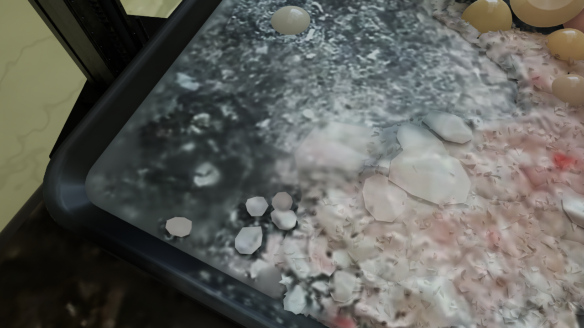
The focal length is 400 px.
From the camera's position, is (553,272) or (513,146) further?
(513,146)

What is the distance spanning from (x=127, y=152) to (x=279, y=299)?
0.134 meters

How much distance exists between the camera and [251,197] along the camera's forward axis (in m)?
0.241

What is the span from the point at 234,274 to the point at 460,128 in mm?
160

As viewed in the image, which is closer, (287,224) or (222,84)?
(287,224)

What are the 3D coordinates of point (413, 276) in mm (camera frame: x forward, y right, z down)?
(212, 63, 59)

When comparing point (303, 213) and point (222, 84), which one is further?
point (222, 84)

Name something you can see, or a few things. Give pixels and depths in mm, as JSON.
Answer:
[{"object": "yellowish rounded dome", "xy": [495, 10], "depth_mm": 282}, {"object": "pale grey chip", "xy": [243, 243], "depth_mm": 227}]

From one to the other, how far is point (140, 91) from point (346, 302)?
19.1cm

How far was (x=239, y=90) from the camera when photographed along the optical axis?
27.8 cm

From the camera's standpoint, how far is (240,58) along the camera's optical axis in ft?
0.957

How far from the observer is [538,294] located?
205mm

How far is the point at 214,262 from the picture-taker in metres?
0.224

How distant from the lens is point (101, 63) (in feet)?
2.991

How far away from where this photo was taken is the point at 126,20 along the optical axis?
958 mm

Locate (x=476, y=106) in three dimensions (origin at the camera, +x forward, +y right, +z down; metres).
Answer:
(0.264, 0.120, -0.037)

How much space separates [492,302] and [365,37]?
0.632 feet

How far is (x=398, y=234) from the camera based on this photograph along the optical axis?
222 mm
